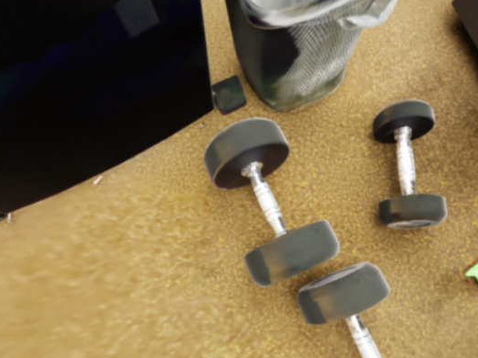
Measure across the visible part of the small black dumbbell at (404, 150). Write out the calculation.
Physical size ≈ 24.9 cm
Opposite edges: (398, 101), (414, 228)
Size in the image = sqrt((414 - 398)^2 + (228 - 101)^2) = 128 px
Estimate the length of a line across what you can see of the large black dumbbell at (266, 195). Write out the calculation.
Physical size ≈ 26.8 cm
Opposite edges: (234, 123), (300, 272)
Size in the image = sqrt((300 - 234)^2 + (272 - 123)^2) = 163 px
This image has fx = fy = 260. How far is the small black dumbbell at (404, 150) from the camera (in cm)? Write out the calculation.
Distance from the camera = focal length * physical size / size in the image = 260 * 24.9 / 128 = 50.6 cm
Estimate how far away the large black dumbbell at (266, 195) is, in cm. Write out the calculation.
Distance from the camera = focal length * physical size / size in the image = 260 * 26.8 / 163 = 42.7 cm
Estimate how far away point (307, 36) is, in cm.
42.3
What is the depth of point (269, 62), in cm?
48.8
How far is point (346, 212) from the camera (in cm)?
56.4
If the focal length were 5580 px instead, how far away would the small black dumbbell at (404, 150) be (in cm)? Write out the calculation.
Distance from the camera = focal length * physical size / size in the image = 5580 * 24.9 / 128 = 1085.5 cm
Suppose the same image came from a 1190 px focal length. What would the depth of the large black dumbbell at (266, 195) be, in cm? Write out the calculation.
Distance from the camera = focal length * physical size / size in the image = 1190 * 26.8 / 163 = 195.7 cm
